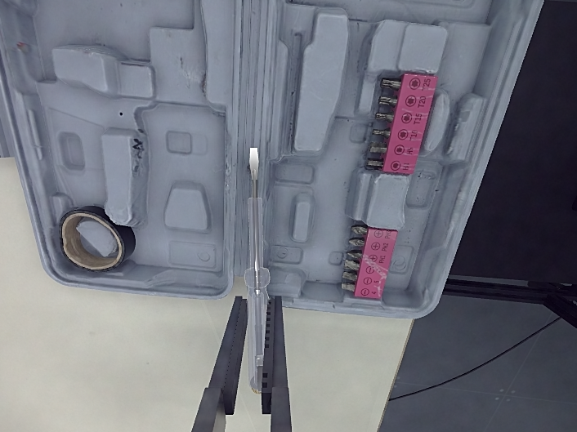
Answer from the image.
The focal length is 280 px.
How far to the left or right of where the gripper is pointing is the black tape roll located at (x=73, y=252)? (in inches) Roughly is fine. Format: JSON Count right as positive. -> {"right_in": -5}
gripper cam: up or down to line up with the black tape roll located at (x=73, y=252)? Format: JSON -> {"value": "up"}
